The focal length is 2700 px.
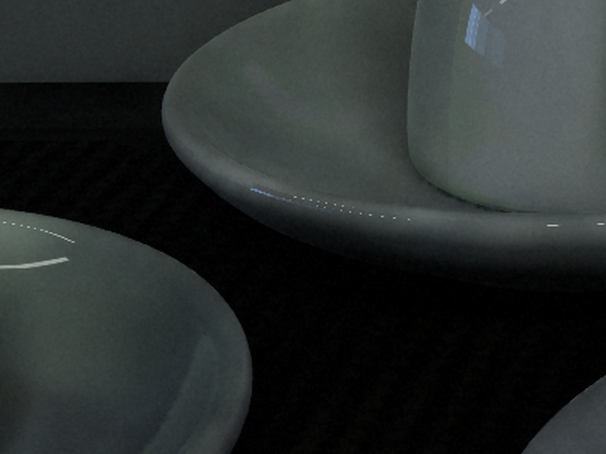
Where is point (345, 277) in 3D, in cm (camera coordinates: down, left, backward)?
(0.7, -0.6, -37.1)

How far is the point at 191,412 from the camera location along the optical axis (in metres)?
0.294

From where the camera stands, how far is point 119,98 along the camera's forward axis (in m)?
0.455

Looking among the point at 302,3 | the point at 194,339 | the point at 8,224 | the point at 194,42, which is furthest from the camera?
the point at 194,42

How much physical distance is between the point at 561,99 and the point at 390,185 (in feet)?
0.110

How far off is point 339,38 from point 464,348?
0.277 feet

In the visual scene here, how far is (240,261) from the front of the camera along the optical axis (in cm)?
38.0

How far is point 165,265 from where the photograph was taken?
0.322 meters

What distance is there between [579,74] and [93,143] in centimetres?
10.7

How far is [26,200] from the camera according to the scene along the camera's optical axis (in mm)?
411

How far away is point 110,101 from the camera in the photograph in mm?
454

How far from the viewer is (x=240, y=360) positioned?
11.60 inches

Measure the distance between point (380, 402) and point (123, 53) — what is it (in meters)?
0.145

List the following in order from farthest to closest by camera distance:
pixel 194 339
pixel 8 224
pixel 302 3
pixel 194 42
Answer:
pixel 194 42
pixel 302 3
pixel 8 224
pixel 194 339

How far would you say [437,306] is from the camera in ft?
1.177

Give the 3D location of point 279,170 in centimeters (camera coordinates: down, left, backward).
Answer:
(-0.8, 0.3, -37.4)

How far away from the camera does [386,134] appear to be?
39.5 cm

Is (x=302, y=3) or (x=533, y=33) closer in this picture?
(x=533, y=33)

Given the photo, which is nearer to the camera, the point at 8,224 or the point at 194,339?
the point at 194,339

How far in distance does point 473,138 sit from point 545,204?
0.014 m

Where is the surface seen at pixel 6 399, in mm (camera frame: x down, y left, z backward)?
(20, 35, -320)

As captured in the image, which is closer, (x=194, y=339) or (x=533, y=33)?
(x=194, y=339)

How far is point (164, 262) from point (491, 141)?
0.058 metres
